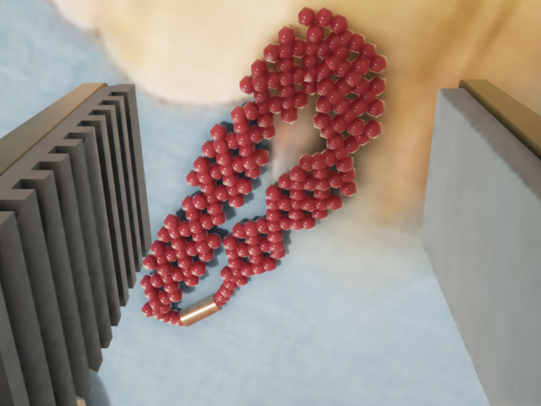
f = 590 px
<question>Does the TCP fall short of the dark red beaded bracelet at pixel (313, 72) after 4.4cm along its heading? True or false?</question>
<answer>False.</answer>
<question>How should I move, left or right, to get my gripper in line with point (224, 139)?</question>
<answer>left</answer>
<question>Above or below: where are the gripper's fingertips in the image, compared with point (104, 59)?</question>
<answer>Below.</answer>
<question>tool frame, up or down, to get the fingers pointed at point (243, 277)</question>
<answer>down</answer>
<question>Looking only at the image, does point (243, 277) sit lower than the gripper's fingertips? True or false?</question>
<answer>True.</answer>
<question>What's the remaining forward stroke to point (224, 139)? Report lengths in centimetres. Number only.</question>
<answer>3.3</answer>
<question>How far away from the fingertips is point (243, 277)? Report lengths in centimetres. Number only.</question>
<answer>5.2</answer>
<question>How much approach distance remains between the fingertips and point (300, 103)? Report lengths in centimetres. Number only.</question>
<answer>3.3</answer>
